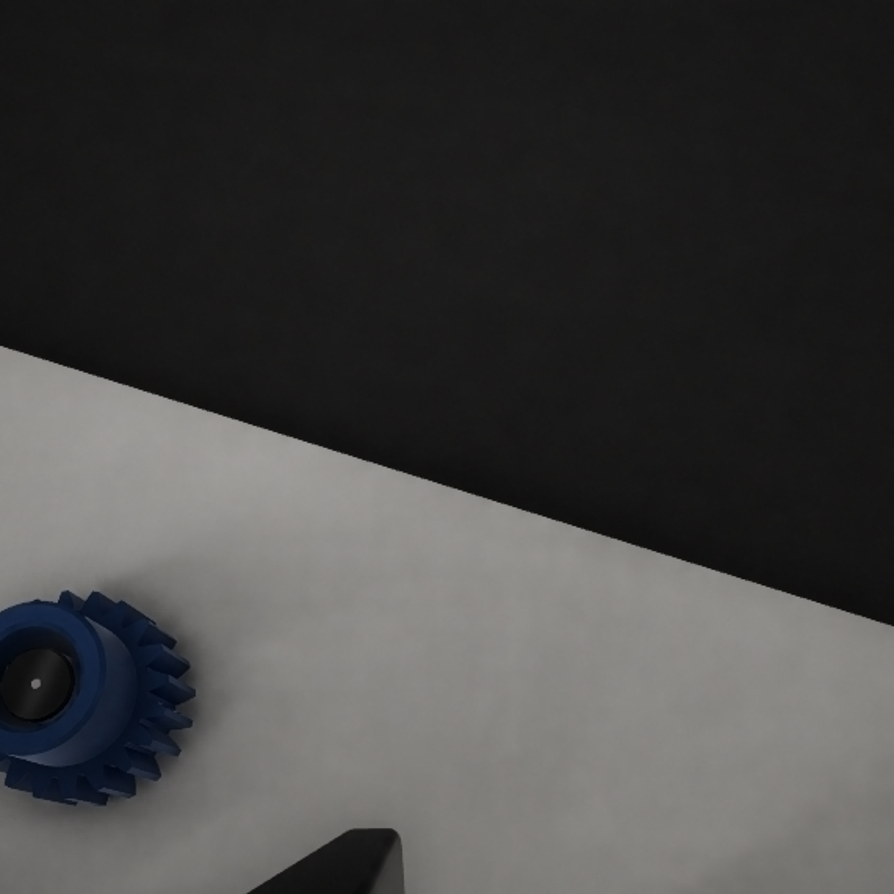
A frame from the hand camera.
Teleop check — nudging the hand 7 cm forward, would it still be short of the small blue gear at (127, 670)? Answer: No.
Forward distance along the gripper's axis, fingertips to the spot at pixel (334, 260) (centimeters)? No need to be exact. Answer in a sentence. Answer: For the fingertips to be even with the spot at pixel (334, 260), the arm must advance 8 cm.
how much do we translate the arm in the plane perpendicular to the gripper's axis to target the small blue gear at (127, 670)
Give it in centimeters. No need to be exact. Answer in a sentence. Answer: The in-plane displacement between the gripper axis and the small blue gear at (127, 670) amounts to 6 cm to the left and 1 cm up.
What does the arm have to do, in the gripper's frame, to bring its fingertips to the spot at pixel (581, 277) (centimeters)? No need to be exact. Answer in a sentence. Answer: Move the gripper 1 cm to the left, 4 cm up and 8 cm forward.
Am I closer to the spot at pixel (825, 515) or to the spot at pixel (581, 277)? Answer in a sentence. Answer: Of the spot at pixel (825, 515) and the spot at pixel (581, 277), the one the claw is nearest to is the spot at pixel (825, 515).
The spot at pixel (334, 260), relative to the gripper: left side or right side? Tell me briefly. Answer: The spot at pixel (334, 260) lies to the gripper's left.
